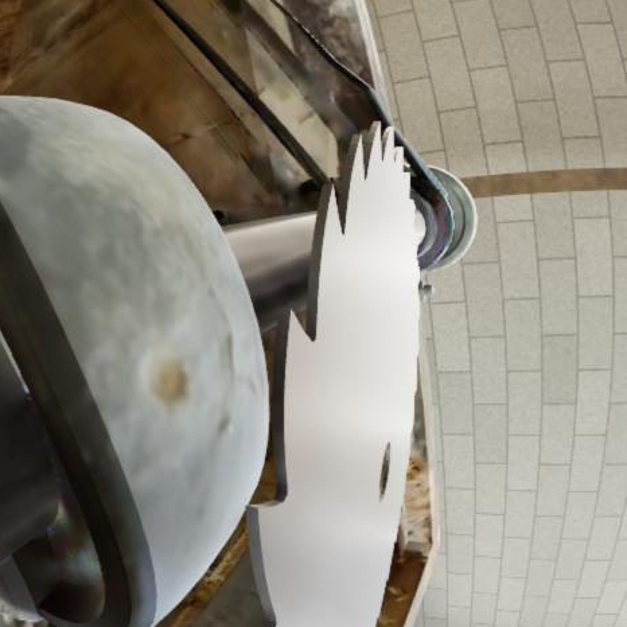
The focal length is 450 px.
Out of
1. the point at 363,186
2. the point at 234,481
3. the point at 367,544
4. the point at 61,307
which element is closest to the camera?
the point at 61,307

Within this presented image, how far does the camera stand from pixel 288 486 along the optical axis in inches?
2.95

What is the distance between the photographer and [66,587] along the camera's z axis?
0.06 meters

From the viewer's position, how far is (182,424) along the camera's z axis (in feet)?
0.14

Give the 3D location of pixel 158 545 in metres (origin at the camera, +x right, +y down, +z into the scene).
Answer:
(-0.017, 0.024, 0.041)

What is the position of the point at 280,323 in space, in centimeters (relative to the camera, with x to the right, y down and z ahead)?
(-0.5, 0.2, 7.3)

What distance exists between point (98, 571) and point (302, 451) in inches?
1.69

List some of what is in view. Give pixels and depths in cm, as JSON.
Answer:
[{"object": "grey bearing housing", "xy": [172, 304], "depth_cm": 4.5}, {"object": "grey circular saw blade", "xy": [363, 256], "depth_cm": 12.5}, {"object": "dark drive belt", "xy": [413, 162], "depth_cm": 31.9}]

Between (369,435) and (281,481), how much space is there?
81mm

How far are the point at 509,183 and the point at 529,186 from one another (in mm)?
83

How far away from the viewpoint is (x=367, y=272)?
0.13 m

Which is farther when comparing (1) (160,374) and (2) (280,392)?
(2) (280,392)

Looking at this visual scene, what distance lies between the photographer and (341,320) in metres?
0.10

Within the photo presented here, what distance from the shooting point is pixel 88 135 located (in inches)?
1.80

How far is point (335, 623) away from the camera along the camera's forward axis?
123mm

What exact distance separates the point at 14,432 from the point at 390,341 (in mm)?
156

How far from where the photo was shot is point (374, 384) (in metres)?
0.15

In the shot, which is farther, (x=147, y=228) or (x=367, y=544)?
(x=367, y=544)
